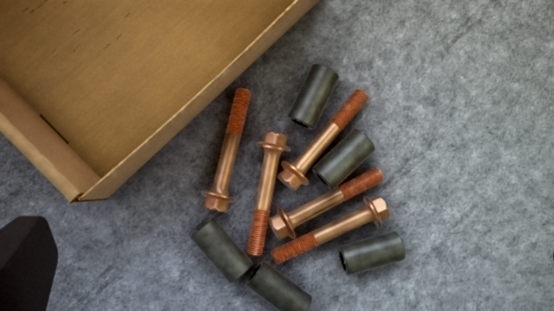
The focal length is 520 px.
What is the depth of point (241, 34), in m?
0.315
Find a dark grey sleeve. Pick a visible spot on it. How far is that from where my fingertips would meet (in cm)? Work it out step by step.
Where the fingertips would meet: pixel (306, 237), depth ≈ 8.9 cm
Dark grey sleeve: pixel (220, 244), depth ≈ 29.4 cm
Forward = object depth - fingertip depth = 29.4 - 8.9 = 20.5 cm
Right of the fingertips ≈ -3.7 cm
Down from the fingertips ≈ 3.6 cm
Straight-line distance = √(forward² + right² + down²) = √(20.5² + (-3.7)² + 3.6²) = 21.1 cm
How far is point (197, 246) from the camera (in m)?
0.300
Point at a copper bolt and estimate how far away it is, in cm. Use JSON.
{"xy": [239, 106], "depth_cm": 30.5}
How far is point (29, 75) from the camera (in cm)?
30.3
